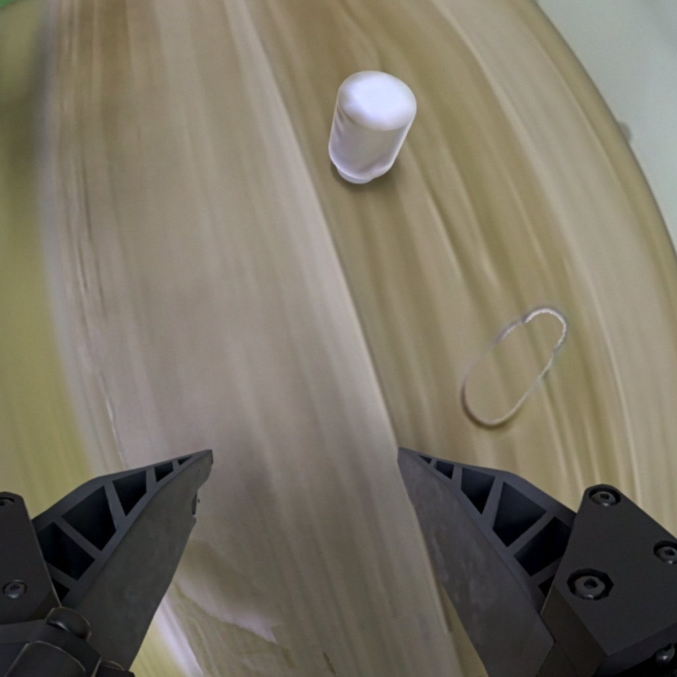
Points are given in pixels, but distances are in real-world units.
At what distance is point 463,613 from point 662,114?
0.999 feet

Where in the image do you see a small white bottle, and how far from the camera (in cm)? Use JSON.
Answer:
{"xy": [379, 123], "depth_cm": 14.5}

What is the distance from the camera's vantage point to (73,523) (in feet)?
0.21

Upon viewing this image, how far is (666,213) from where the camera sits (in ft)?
0.74

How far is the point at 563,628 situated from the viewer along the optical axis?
3.7 cm

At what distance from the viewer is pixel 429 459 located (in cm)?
10.4

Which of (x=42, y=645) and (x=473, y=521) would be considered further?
(x=473, y=521)

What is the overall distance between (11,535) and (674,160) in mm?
348

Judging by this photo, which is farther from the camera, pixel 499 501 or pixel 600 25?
pixel 600 25

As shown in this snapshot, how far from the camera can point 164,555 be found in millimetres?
74

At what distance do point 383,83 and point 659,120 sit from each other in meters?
0.21

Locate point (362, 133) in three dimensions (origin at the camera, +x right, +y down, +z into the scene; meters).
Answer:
(0.010, -0.080, 0.151)

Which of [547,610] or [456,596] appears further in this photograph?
[456,596]

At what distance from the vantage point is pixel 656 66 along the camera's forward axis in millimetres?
178

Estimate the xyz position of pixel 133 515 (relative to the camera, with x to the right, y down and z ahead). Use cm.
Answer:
(-3.6, 3.2, 6.5)

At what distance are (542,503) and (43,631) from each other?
78 mm

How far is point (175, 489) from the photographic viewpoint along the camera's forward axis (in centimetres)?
8.4

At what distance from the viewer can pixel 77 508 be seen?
6.5cm
